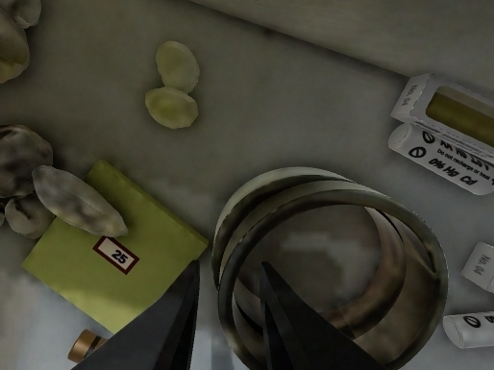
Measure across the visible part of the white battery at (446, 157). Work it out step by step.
True size ≈ 1.4 cm
Edge pixels: (438, 173), (453, 146)
Size in pixels = √((453 − 438)² + (173 − 146)²) = 31 px
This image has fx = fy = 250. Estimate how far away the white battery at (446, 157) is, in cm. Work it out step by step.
Distance from the camera = focal length × true size ÷ size in pixels = 250 × 1.4 ÷ 31 = 11.3 cm
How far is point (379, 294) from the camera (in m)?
0.129
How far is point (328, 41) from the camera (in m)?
0.116
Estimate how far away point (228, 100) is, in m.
0.128
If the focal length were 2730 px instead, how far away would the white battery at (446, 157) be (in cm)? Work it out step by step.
Distance from the camera = focal length × true size ÷ size in pixels = 2730 × 1.4 ÷ 31 = 123.3 cm
